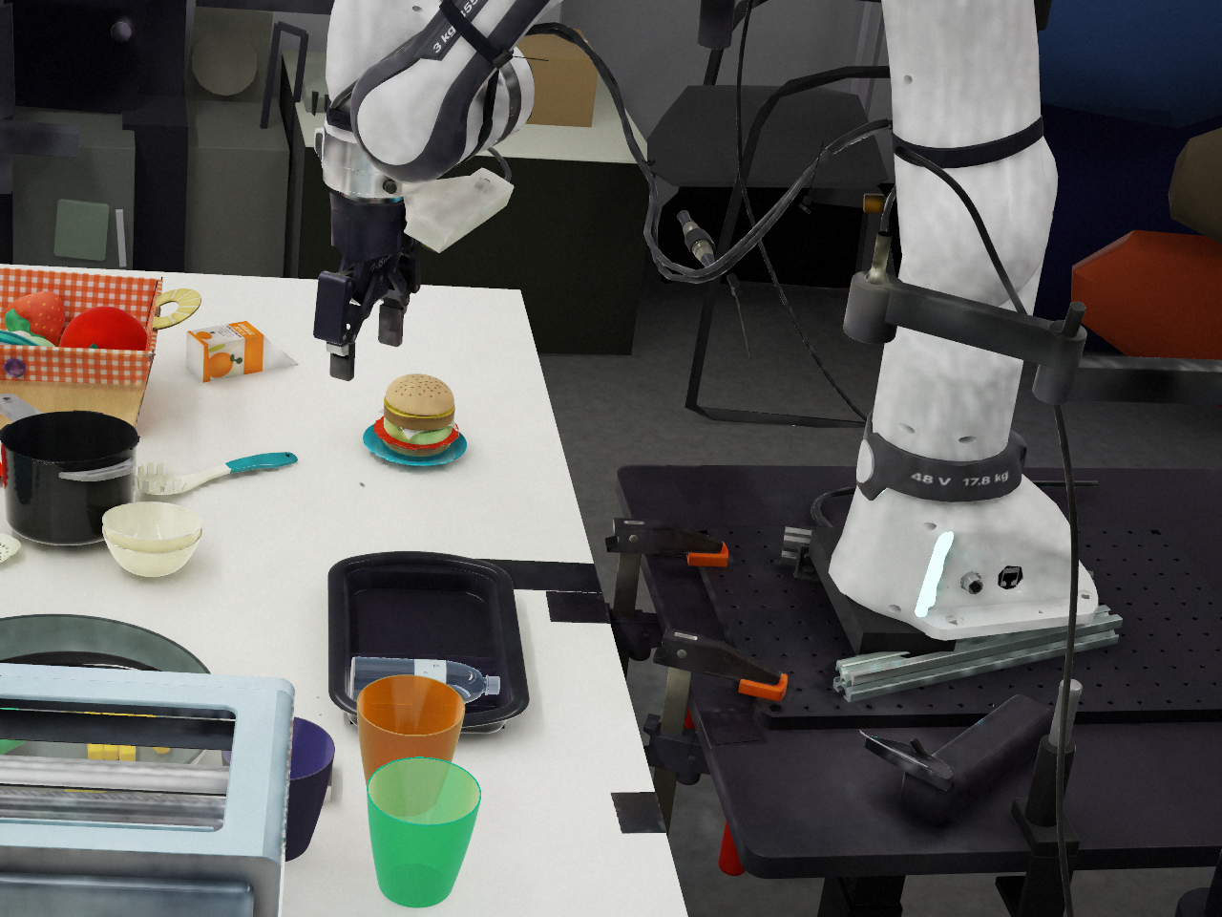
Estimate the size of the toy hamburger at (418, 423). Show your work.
Physical span ≈ 7.9 cm
Opposite edges: (407, 455), (435, 377)
Apparent span = √((435 - 407)² + (455 - 377)²) = 83 px
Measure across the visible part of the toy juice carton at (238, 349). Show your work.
Physical span ≈ 5.4 cm
Opposite edges: (234, 322), (243, 374)
Apparent span = √((243 - 234)² + (374 - 322)²) = 53 px
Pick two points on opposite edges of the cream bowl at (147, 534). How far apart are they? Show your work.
Physical span ≈ 8.2 cm
Opposite edges: (104, 527), (201, 527)
Apparent span = 201 - 104 = 97 px
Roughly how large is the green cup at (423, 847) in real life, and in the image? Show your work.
Physical span ≈ 10.2 cm
Opposite edges: (423, 757), (423, 907)
Apparent span = 907 - 757 = 150 px
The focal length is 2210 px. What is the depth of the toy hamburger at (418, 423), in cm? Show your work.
Distance = focal length × physical span / apparent span = 2210 × 7.9 / 83 = 210.3 cm
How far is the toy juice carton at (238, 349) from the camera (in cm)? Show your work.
Distance = focal length × physical span / apparent span = 2210 × 5.4 / 53 = 225.2 cm
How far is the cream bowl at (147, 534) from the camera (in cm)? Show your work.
Distance = focal length × physical span / apparent span = 2210 × 8.2 / 97 = 186.8 cm
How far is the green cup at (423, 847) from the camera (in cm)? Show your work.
Distance = focal length × physical span / apparent span = 2210 × 10.2 / 150 = 150.3 cm
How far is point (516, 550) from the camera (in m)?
1.98
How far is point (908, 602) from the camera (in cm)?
178.1
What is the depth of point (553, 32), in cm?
172.4
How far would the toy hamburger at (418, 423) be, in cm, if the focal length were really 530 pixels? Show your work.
Distance = focal length × physical span / apparent span = 530 × 7.9 / 83 = 50.4 cm
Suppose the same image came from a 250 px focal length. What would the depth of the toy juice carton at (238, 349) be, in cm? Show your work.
Distance = focal length × physical span / apparent span = 250 × 5.4 / 53 = 25.5 cm
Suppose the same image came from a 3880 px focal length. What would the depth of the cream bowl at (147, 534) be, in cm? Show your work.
Distance = focal length × physical span / apparent span = 3880 × 8.2 / 97 = 328.0 cm
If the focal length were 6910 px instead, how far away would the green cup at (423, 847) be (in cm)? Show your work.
Distance = focal length × physical span / apparent span = 6910 × 10.2 / 150 = 469.9 cm
